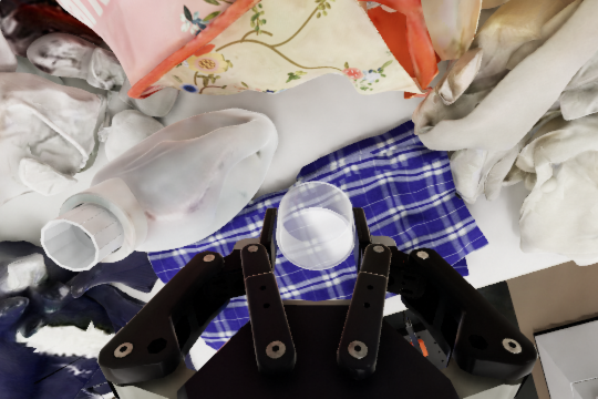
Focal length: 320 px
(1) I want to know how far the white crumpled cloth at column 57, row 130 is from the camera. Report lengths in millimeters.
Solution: 383 mm
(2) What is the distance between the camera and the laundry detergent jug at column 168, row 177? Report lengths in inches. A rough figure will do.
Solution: 10 in
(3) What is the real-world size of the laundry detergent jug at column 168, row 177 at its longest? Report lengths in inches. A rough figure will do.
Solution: 9 in
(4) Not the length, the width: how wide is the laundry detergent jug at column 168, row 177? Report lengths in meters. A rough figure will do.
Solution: 0.10 m
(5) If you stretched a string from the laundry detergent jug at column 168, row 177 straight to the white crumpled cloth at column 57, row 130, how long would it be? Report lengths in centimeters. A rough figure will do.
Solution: 24 cm
